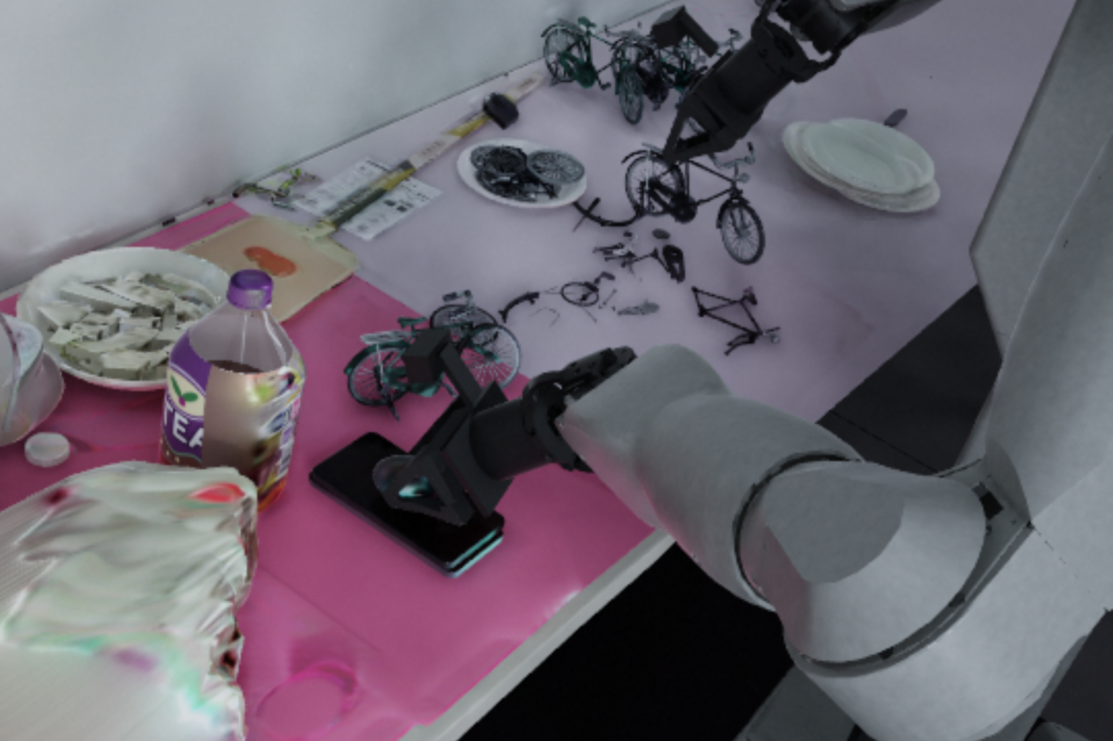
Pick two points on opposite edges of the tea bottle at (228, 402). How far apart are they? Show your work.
Real size: about 10.6 cm
Opposite edges: (164, 391), (298, 415)
Apparent size = sqrt((298 - 164)^2 + (415 - 391)^2) = 136 px
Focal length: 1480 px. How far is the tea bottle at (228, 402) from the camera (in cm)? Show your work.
Distance = focal length * real size / apparent size = 1480 * 10.6 / 136 = 115.4 cm
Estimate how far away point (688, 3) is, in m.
2.129
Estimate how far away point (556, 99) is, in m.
1.849
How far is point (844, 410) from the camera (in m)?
2.691
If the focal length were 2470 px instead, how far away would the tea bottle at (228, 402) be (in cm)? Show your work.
Distance = focal length * real size / apparent size = 2470 * 10.6 / 136 = 192.5 cm
